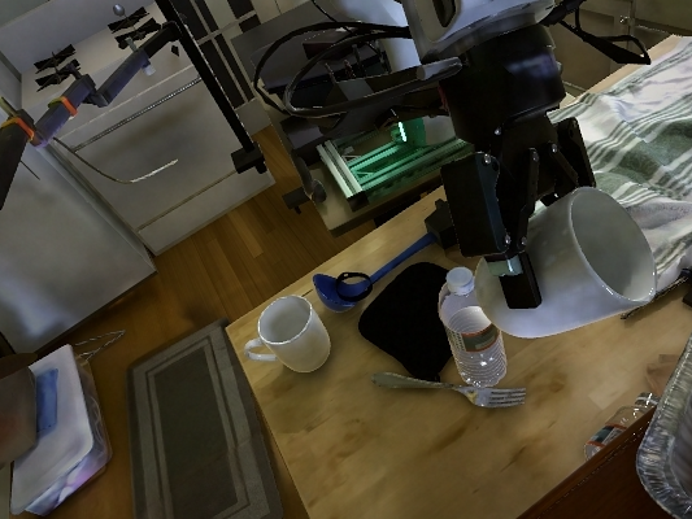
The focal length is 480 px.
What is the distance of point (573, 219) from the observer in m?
0.34

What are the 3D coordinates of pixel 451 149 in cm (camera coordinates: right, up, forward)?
(22.4, 23.2, 101.2)

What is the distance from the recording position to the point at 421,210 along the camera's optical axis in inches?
34.08

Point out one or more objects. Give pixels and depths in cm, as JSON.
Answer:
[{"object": "white mug", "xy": [573, 235], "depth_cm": 27.5}, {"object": "storage box", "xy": [61, 462], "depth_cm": 178.1}]

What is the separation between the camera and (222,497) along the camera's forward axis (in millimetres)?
1623

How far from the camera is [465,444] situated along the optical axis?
1.902 ft

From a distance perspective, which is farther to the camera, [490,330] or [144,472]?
[144,472]

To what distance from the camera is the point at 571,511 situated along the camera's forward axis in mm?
366

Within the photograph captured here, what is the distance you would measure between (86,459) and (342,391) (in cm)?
156.3

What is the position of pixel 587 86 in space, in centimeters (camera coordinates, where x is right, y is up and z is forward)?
(90.2, 64.6, 176.0)

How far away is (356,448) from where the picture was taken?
2.043 feet

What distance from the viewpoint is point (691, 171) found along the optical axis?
2.365ft

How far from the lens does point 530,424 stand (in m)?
0.57

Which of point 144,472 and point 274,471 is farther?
point 144,472

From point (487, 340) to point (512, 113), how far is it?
1.032 feet

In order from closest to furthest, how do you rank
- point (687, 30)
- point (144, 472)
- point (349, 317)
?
point (349, 317) < point (687, 30) < point (144, 472)

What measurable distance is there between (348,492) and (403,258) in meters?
0.35

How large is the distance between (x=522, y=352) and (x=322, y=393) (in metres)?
0.28
